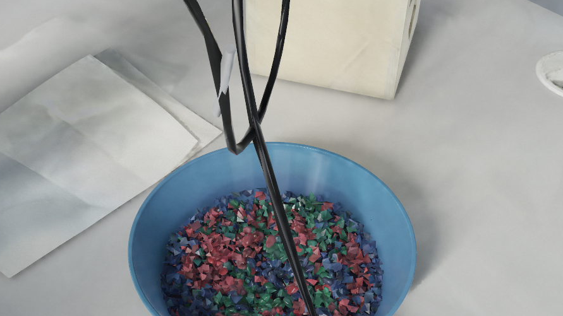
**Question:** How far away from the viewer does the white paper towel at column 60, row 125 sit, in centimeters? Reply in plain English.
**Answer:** The white paper towel at column 60, row 125 is at a depth of 61.2 centimetres.

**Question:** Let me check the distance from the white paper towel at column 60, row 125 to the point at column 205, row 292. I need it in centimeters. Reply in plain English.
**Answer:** The distance separating the white paper towel at column 60, row 125 and the point at column 205, row 292 is roughly 24.6 centimetres.

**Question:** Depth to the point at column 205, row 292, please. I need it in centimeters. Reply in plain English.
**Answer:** From the lens, the point at column 205, row 292 is about 44.4 centimetres away.

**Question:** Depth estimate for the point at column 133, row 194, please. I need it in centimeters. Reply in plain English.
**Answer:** The depth of the point at column 133, row 194 is 55.4 centimetres.

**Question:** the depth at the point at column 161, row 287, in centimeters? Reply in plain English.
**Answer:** The distance between the lens and the point at column 161, row 287 is 44.7 centimetres.

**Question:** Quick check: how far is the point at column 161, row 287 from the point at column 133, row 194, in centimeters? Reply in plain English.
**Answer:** Measured point to point, the point at column 161, row 287 and the point at column 133, row 194 are 12.5 centimetres apart.

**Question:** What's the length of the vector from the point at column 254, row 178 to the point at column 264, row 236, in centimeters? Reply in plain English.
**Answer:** The point at column 254, row 178 and the point at column 264, row 236 are 4.4 centimetres apart.

